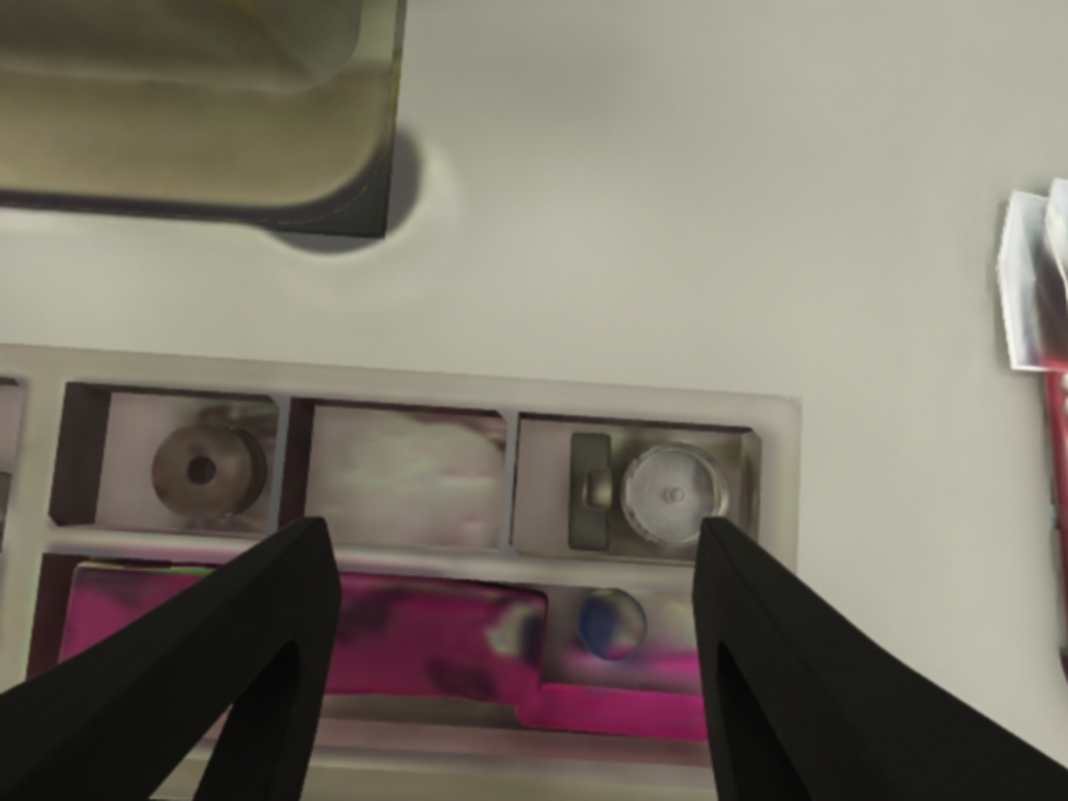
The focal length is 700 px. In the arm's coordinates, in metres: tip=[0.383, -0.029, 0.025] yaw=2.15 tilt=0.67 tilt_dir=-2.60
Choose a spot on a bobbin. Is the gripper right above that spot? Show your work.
Bobbin: at (185, 472)
Going straight down, the gripper lands at: (528, 528)
Offset right in the picture ≈ -0.071 m
Offset up in the picture ≈ 0.013 m
Picture right, in the arm's axes = (cos(yaw), sin(yaw)) = (cos(2.15), sin(2.15)) = (-0.547, 0.837)
Picture up, in the arm's axes = (-sin(yaw), cos(yaw)) = (-0.837, -0.547)
Move = offset right * picture right + offset up * picture up = -0.071 * (-0.547, 0.837) + 0.013 * (-0.837, -0.547) = (0.028, -0.067) m
Goal = tip + move = (0.383, -0.029) + (0.028, -0.067) = (0.411, -0.096) m
Length of the move = sqrt(0.028^2 + (-0.067)^2) = 0.073 m
Lined up (within 0.02 m)? 0.073 >= 0.02, so no
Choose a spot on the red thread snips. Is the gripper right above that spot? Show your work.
Red thread snips: at (1054, 277)
Going straight down, the gripper lands at: (528, 528)
Offset right in the picture ≈ 0.108 m
Offset up in the picture ≈ 0.051 m
Picture right, in the arm's axes = (cos(yaw), sin(yaw)) = (cos(2.15), sin(2.15)) = (-0.547, 0.837)
Picture up, in the arm's axes = (-sin(yaw), cos(yaw)) = (-0.837, -0.547)
Move = offset right * picture right + offset up * picture up = 0.108 * (-0.547, 0.837) + 0.051 * (-0.837, -0.547) = (-0.102, 0.062) m
Goal = tip + move = (0.383, -0.029) + (-0.102, 0.062) = (0.281, 0.033) m
Length of the move = sqrt((-0.102)^2 + 0.062^2) = 0.119 m
Lined up (within 0.02 m)? 0.119 >= 0.02, so no
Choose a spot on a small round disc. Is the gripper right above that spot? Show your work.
Small round disc: at (625, 622)
Going straight down, the gripper lands at: (528, 528)
Offset right in the picture ≈ 0.020 m
Offset up in the picture ≈ -0.018 m
Picture right, in the arm's axes = (cos(yaw), sin(yaw)) = (cos(2.15), sin(2.15)) = (-0.547, 0.837)
Picture up, in the arm's axes = (-sin(yaw), cos(yaw)) = (-0.837, -0.547)
Move = offset right * picture right + offset up * picture up = 0.020 * (-0.547, 0.837) + (-0.018) * (-0.837, -0.547) = (0.004, 0.027) m
Goal = tip + move = (0.383, -0.029) + (0.004, 0.027) = (0.387, -0.002) m
Length of the move = sqrt(0.004^2 + 0.027^2) = 0.027 m
Lined up (within 0.02 m)? 0.027 >= 0.02, so no
